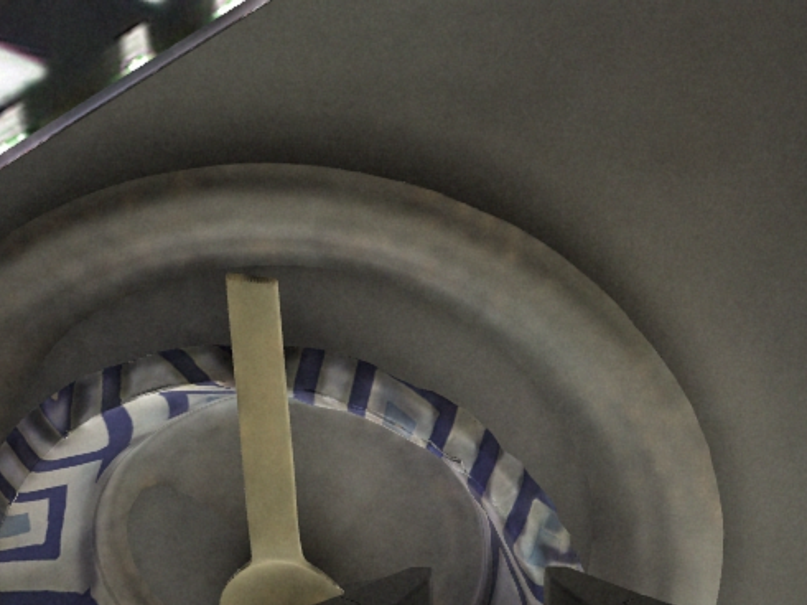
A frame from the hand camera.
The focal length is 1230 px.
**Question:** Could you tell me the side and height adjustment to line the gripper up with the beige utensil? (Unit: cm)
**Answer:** To line the gripper up with the beige utensil, it should move 4.8 centimeters left and 2.7 centimeters up.

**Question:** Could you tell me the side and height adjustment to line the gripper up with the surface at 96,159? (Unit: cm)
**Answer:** To line the gripper up with the surface at 96,159, it should move 9.2 centimeters left and 6.1 centimeters up.

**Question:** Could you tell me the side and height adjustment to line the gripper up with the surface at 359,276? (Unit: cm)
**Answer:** To line the gripper up with the surface at 359,276, it should move 3.1 centimeters left and 3.2 centimeters up.

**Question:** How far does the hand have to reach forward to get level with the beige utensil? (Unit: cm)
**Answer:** To be level with the beige utensil, the gripper must still advance 5.1 centimeters.

